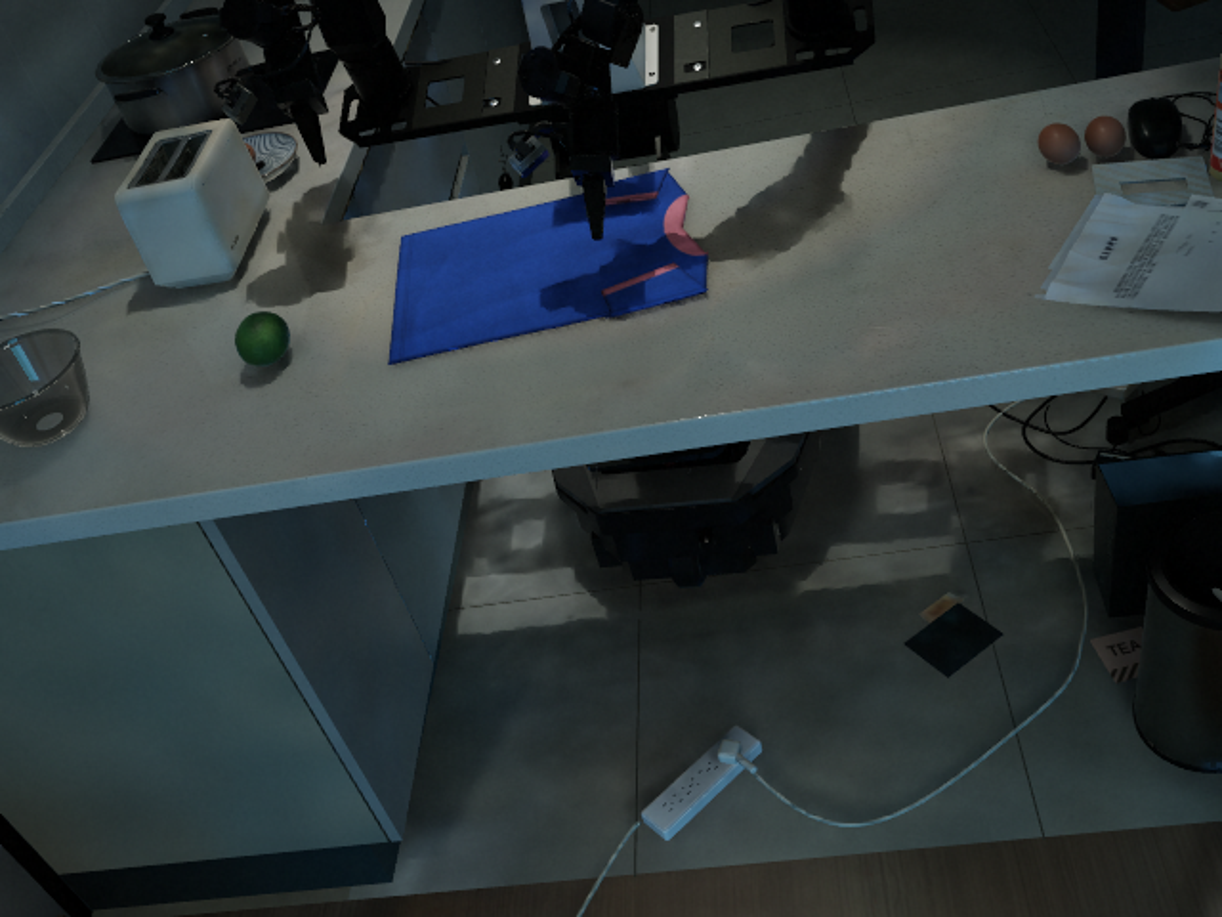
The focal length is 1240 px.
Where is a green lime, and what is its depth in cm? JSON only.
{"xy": [268, 346], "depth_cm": 154.7}
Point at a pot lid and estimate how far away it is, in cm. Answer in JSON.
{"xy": [176, 37], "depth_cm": 222.9}
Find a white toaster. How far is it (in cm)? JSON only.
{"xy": [189, 211], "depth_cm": 170.1}
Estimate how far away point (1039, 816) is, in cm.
180.8
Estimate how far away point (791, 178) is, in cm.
165.8
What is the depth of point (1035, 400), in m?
2.477
